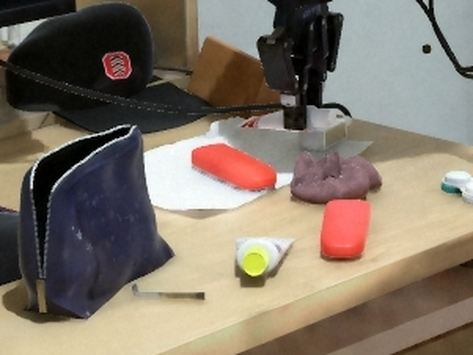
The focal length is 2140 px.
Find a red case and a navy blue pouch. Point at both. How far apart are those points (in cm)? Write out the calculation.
Red case: pixel (340, 226), depth ≈ 186.5 cm
Navy blue pouch: pixel (96, 223), depth ≈ 172.4 cm
Gap across the image ≈ 19.4 cm
Depth gap = 186.5 − 172.4 = 14.1 cm
Distance = √(gap across the image² + depth gap²) = √(19.4² + 14.1²) = 24.0 cm
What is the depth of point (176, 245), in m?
1.884
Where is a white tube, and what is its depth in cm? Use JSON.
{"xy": [241, 245], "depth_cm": 179.8}
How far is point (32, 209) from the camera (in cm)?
168.6
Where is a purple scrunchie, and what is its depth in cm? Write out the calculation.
Position in the image: (349, 178)
Edges: (292, 178), (381, 178)
Size in pixels = 381 − 292 = 89 px
True size ≈ 8.4 cm
Distance = focal length × true size / size in pixels = 2140 × 8.4 / 89 = 202.0 cm
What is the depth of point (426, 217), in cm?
195.1
